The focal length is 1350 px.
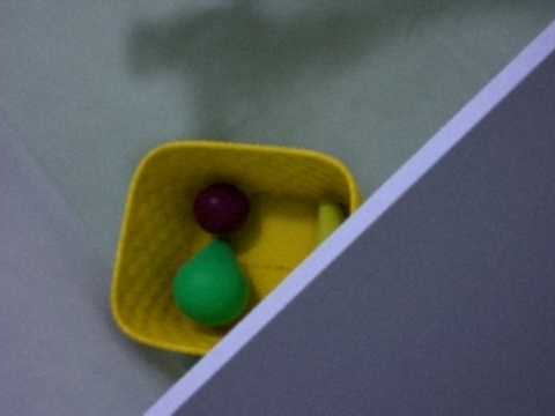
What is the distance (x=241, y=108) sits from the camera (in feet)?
4.207

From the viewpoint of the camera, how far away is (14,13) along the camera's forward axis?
142.0cm

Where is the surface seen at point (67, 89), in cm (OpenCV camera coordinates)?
(-21.4, -12.1, 137.2)

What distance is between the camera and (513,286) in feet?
2.303

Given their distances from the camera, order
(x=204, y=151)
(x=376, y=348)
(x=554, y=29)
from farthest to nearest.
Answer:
(x=204, y=151) → (x=376, y=348) → (x=554, y=29)

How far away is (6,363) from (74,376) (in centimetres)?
8.8

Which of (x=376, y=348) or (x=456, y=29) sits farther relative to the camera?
(x=456, y=29)

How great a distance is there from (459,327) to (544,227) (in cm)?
7.4

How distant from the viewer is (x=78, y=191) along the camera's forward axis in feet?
4.402

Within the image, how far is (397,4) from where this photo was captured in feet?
4.053

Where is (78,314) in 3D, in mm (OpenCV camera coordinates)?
(-170, 91, 1146)

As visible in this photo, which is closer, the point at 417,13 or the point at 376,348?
the point at 376,348

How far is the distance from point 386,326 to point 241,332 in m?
0.107

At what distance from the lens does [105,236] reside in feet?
4.323

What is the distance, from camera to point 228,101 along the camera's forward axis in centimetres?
129.0

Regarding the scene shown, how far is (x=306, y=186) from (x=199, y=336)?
16.4cm

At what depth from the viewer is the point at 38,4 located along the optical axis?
4.623 feet
